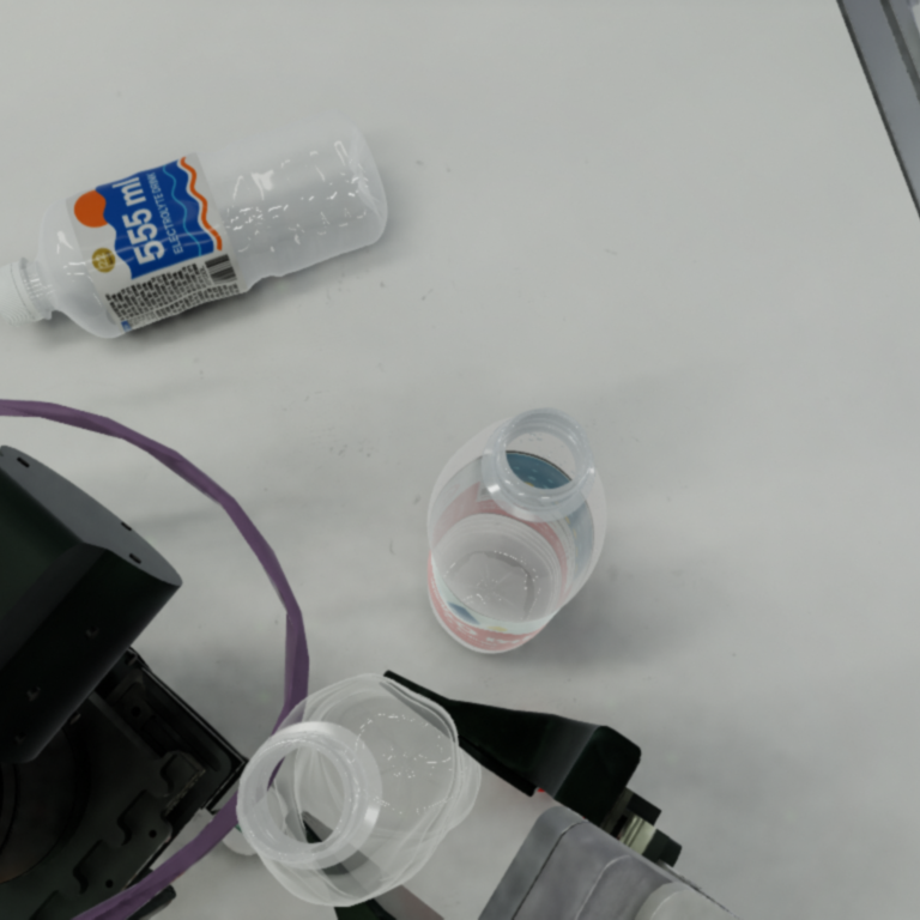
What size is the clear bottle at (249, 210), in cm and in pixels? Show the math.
Real span ≈ 18.6 cm
Edges: (18, 291), (376, 167)
Apparent span = √((376 − 18)² + (291 − 167)²) = 379 px
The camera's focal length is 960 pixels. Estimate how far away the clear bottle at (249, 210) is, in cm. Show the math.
Depth = focal length × real span ÷ apparent span = 960 × 18.6 ÷ 379 = 47.1 cm
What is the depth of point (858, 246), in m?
0.543
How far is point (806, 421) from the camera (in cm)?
51.0
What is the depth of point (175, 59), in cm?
57.0
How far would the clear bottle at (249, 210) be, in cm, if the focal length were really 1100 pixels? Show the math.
Depth = focal length × real span ÷ apparent span = 1100 × 18.6 ÷ 379 = 54.0 cm
